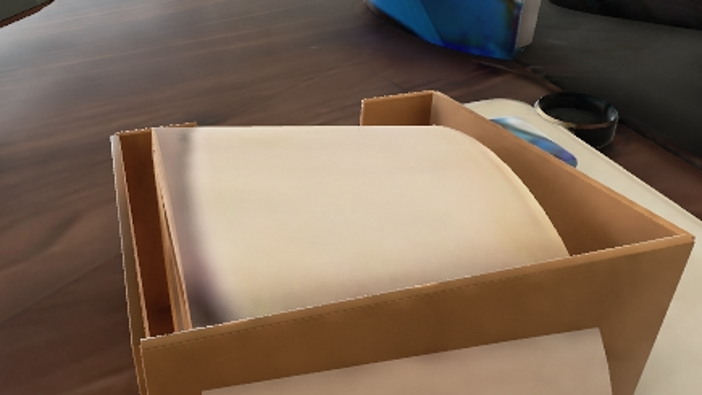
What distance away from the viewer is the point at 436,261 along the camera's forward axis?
106 millimetres

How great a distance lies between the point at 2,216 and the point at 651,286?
20.7 centimetres

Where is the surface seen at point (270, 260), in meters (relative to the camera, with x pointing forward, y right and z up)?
(0.097, -0.013, -0.009)

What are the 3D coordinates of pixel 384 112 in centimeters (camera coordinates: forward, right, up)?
(16.6, 0.7, 2.4)

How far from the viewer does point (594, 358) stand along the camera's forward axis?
111mm

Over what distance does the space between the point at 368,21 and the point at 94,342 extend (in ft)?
0.92

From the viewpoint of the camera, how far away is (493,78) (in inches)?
12.86

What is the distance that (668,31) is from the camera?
1.232 ft

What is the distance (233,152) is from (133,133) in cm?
4.6

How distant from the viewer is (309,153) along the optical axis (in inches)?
4.54

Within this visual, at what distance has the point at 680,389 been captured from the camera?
0.17 metres

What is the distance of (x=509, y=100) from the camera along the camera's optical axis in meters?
0.28

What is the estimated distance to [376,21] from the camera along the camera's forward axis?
0.39 meters

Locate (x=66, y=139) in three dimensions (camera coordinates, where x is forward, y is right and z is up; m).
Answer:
(0.261, -0.131, 0.027)

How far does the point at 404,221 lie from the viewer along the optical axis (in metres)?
0.11
